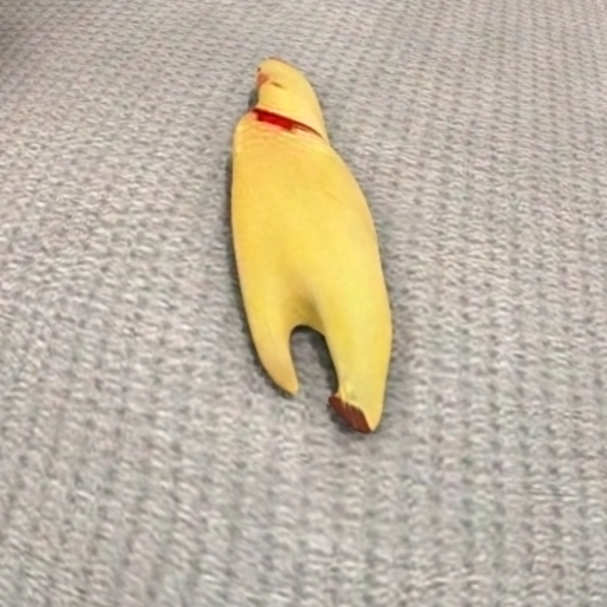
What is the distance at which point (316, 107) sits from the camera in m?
0.246

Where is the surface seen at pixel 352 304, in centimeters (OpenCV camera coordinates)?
(1.7, 0.0, 19.3)

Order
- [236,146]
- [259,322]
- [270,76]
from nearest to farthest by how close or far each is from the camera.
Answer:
[259,322]
[236,146]
[270,76]

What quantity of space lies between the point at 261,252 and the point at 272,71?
0.102m

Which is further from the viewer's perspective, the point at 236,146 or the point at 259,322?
the point at 236,146

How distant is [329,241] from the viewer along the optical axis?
7.84 inches

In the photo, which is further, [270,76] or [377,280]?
[270,76]

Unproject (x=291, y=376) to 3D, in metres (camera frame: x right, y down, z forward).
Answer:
(-0.004, 0.025, 0.191)

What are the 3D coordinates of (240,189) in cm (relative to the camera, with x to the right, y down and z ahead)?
(-2.5, -4.5, 21.1)

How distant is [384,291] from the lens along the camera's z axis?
20.0 centimetres

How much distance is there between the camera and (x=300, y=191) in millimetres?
206

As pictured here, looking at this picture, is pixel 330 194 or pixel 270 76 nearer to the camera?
pixel 330 194

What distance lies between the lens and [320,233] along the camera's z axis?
0.200 metres

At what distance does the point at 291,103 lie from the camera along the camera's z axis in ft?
0.764

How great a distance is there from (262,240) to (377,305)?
0.049 metres

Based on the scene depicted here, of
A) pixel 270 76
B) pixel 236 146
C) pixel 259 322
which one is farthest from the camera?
pixel 270 76

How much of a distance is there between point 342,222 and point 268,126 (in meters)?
0.055

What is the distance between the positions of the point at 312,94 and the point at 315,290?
10.8 cm

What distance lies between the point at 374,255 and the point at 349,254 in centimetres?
1.2

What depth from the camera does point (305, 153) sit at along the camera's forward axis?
0.214 meters

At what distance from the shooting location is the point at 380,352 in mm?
191

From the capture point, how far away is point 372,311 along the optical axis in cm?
19.3
